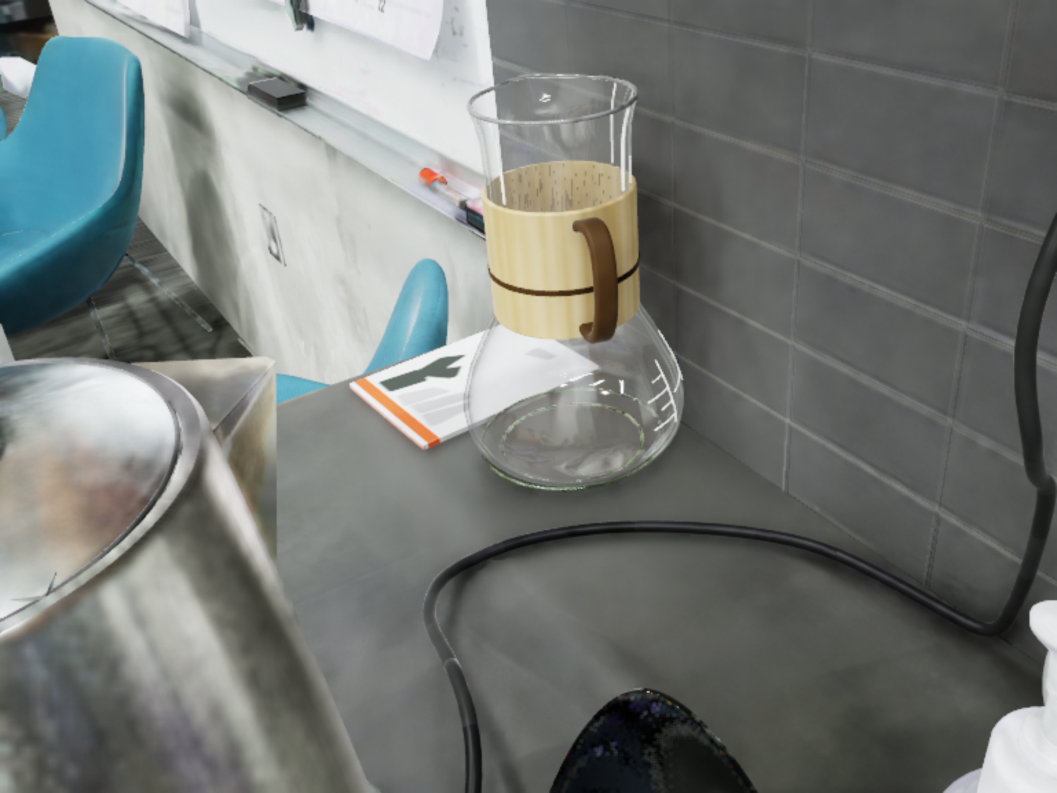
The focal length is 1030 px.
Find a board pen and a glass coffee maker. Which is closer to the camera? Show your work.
Board pen: pixel (439, 185), depth: about 113.6 cm
Glass coffee maker: pixel (573, 262), depth: about 53.1 cm
Compare the depths: 53.1 < 113.6
Closer to the camera: glass coffee maker
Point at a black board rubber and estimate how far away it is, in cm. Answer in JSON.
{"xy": [282, 95], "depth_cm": 149.2}
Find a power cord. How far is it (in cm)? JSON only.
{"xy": [463, 697], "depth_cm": 40.6}
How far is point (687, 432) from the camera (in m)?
0.636
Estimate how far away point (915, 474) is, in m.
0.483
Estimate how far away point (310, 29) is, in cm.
144.4
